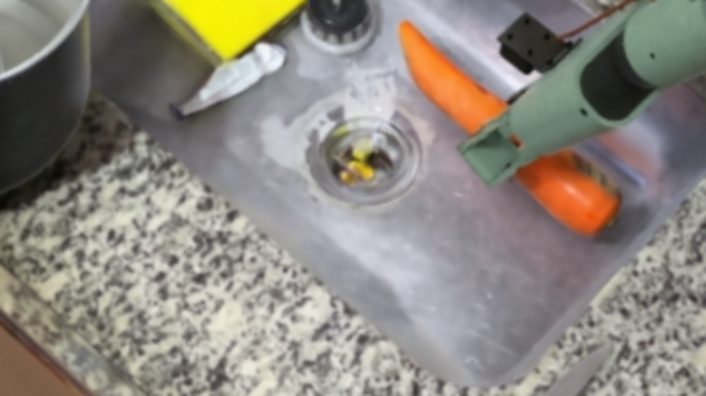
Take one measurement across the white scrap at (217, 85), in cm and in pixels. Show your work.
Real size ≈ 9.0 cm
Opposite edges: (174, 111), (282, 49)
Size in the image = √((282 − 174)² + (111 − 49)²) = 125 px
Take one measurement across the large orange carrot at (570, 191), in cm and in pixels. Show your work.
Real size ≈ 4.3 cm
Opposite edges: (551, 213), (595, 164)
Size in the image = √((595 − 551)² + (213 − 164)²) = 66 px
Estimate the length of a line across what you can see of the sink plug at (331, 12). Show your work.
Real size ≈ 5.1 cm
Opposite edges: (308, 0), (370, 34)
Size in the image = √((370 − 308)² + (34 − 0)²) = 71 px
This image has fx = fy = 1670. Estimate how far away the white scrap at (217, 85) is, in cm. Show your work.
Distance from the camera = focal length × real size / size in the image = 1670 × 9.0 / 125 = 120.2 cm
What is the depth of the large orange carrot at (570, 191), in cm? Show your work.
Distance from the camera = focal length × real size / size in the image = 1670 × 4.3 / 66 = 108.8 cm
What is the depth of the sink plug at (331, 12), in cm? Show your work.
Distance from the camera = focal length × real size / size in the image = 1670 × 5.1 / 71 = 120.0 cm
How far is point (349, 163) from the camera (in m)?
1.166
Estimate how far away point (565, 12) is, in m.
1.117
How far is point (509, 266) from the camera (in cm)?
112.3
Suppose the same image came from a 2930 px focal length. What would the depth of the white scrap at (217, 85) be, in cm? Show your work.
Distance from the camera = focal length × real size / size in the image = 2930 × 9.0 / 125 = 211.0 cm
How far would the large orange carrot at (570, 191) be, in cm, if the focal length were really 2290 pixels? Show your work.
Distance from the camera = focal length × real size / size in the image = 2290 × 4.3 / 66 = 149.2 cm
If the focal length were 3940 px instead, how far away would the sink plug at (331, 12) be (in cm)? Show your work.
Distance from the camera = focal length × real size / size in the image = 3940 × 5.1 / 71 = 283.0 cm
